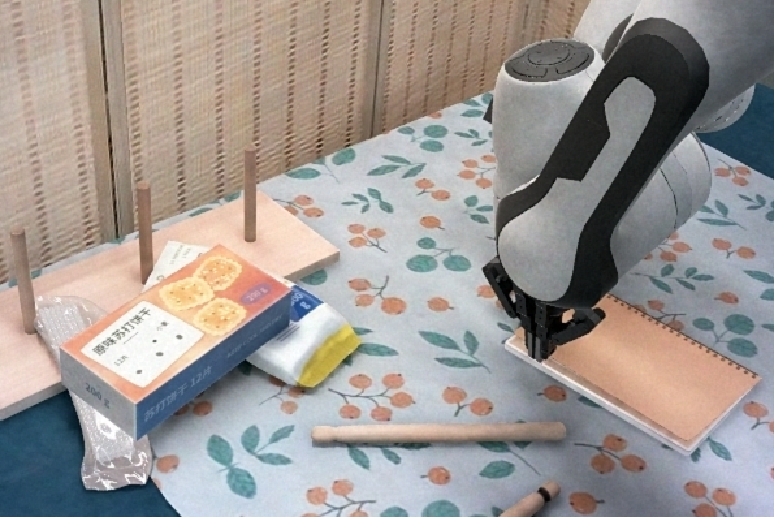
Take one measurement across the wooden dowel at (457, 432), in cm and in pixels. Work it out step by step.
True size ≈ 23.5 cm
Edges: (311, 434), (565, 431)
Size in the image = √((565 − 311)² + (434 − 431)²) = 254 px
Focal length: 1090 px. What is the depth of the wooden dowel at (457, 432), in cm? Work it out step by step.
Depth = focal length × true size ÷ size in the image = 1090 × 23.5 ÷ 254 = 100.8 cm
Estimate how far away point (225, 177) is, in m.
1.542
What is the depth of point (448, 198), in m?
1.342
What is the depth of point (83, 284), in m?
1.136
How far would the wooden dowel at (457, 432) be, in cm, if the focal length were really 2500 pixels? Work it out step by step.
Depth = focal length × true size ÷ size in the image = 2500 × 23.5 ÷ 254 = 231.3 cm
